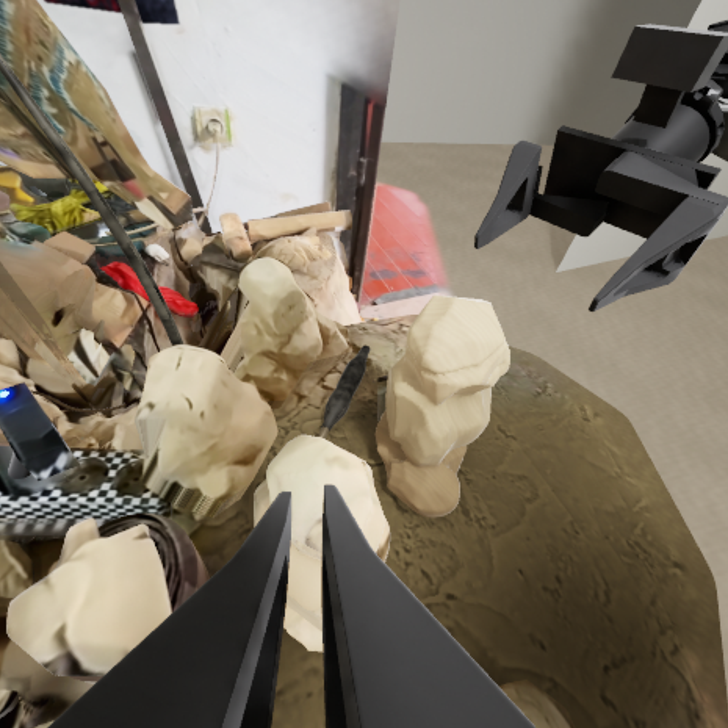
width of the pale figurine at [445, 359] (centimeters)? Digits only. 8.2
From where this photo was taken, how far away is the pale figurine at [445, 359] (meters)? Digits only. 0.253
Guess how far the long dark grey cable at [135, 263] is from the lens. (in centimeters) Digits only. 27.3
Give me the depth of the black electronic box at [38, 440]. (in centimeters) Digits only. 28.7
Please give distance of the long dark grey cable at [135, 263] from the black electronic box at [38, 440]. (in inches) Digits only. 5.8
